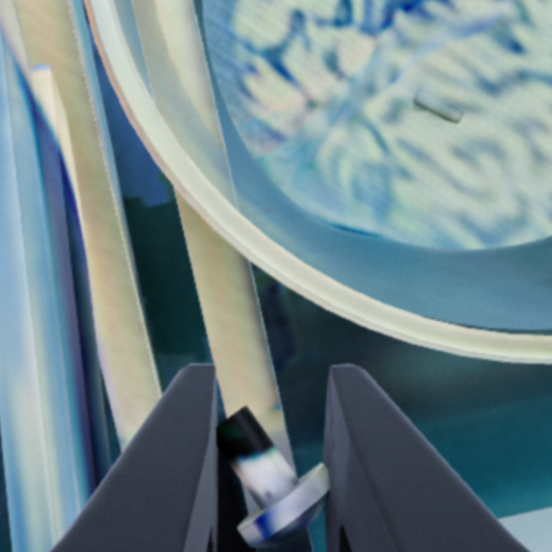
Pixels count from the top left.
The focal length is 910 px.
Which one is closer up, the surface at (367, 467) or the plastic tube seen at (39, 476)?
the surface at (367, 467)
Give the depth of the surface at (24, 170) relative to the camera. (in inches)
about 6.2 inches
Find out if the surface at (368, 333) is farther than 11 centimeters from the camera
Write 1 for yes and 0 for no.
1
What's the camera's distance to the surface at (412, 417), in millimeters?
about 227 millimeters
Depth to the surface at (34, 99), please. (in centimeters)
about 16.8 centimeters
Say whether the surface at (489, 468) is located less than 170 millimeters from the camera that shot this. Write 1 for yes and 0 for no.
0
